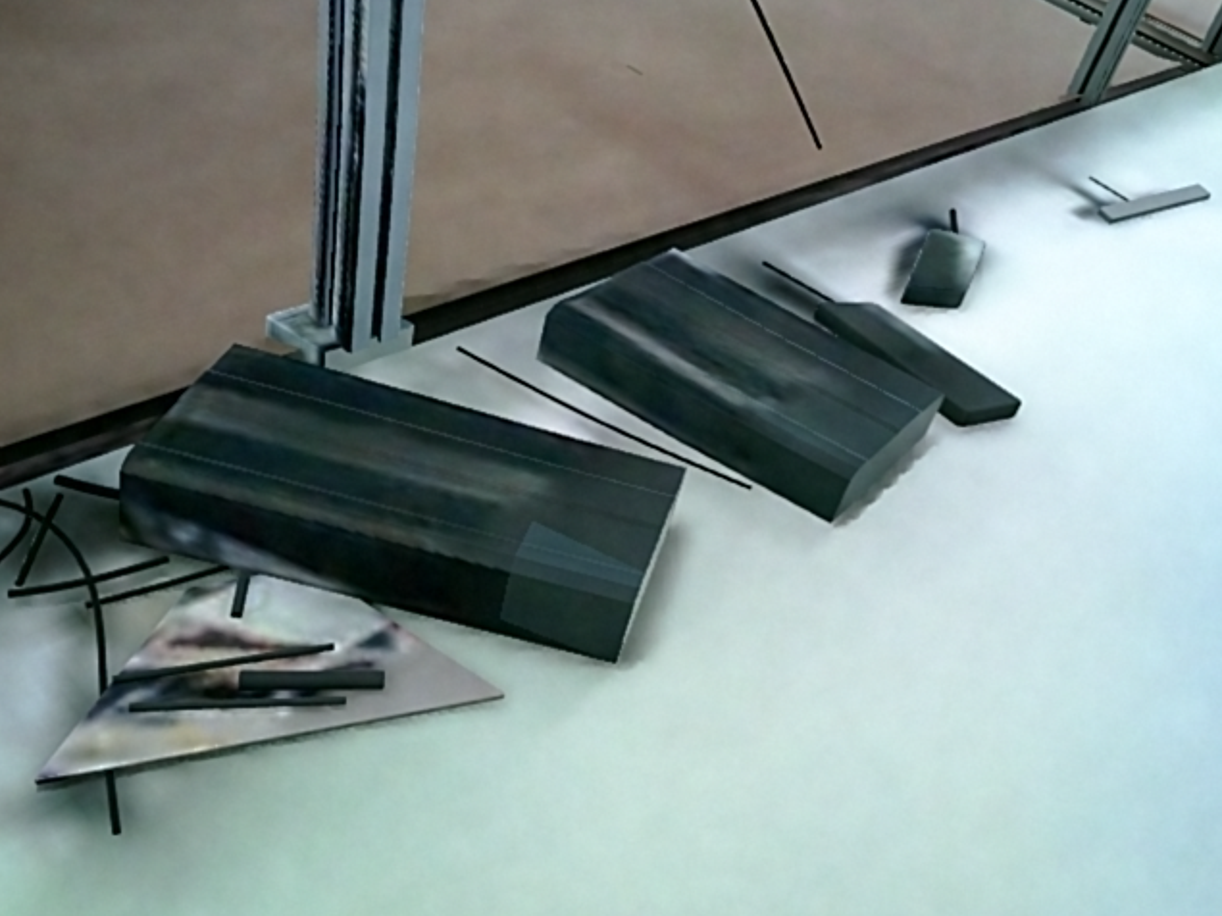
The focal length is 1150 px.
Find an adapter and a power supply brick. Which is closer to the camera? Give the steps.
Adapter: at (932, 283), depth ≈ 99.7 cm
Power supply brick: at (416, 545), depth ≈ 56.8 cm
Comparison: 56.8 < 99.7
Closer: power supply brick
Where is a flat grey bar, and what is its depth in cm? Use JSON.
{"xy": [1159, 203], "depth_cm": 133.1}
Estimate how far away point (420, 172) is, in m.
0.958
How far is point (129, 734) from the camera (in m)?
0.500
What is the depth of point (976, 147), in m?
1.342
